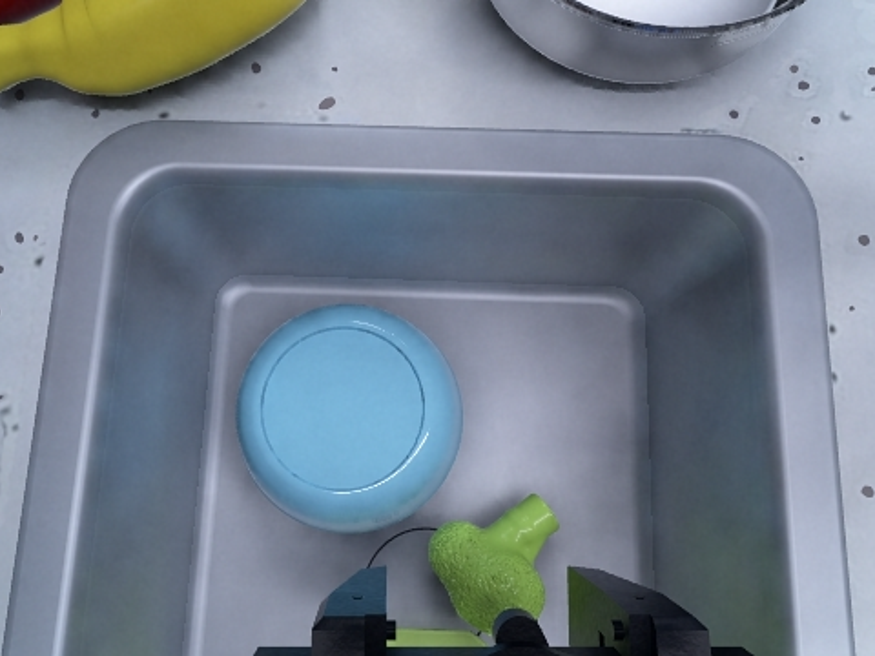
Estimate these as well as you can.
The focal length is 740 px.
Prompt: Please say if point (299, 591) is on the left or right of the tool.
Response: left

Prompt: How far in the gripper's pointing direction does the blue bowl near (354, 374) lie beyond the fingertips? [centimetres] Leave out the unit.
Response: 2.6

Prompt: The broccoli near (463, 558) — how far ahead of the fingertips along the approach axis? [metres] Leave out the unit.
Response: 0.025

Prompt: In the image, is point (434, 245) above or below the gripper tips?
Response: above

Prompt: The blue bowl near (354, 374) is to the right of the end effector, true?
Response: no

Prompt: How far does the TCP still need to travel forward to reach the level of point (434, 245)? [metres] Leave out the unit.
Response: 0.026

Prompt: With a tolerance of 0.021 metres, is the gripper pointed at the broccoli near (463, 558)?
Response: yes

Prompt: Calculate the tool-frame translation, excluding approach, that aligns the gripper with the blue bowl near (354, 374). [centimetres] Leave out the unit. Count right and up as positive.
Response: -3.3, 6.3

